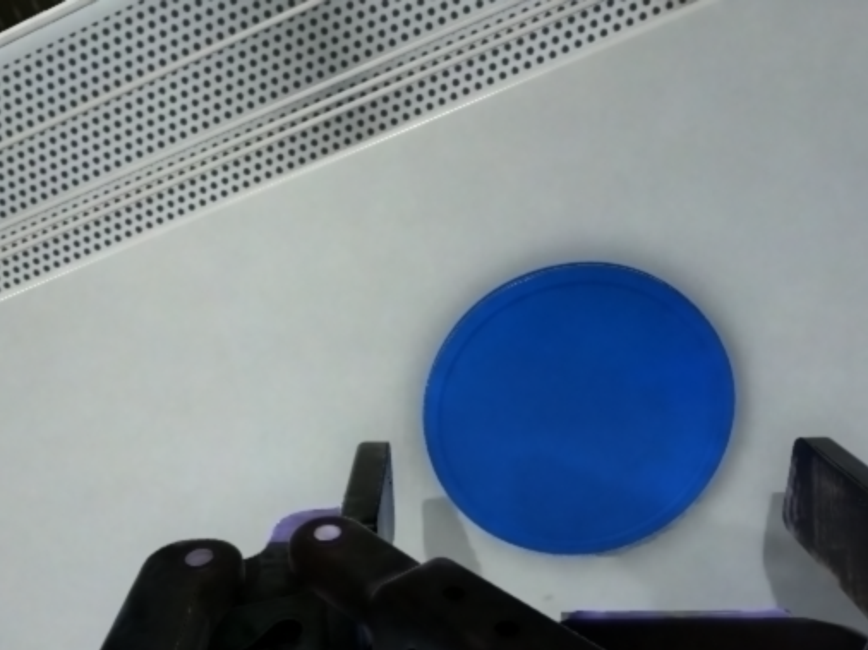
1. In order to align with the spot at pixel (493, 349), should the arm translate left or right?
left
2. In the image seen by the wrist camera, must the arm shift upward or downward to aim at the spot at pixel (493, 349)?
up
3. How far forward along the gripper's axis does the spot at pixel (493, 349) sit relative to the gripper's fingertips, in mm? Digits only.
15
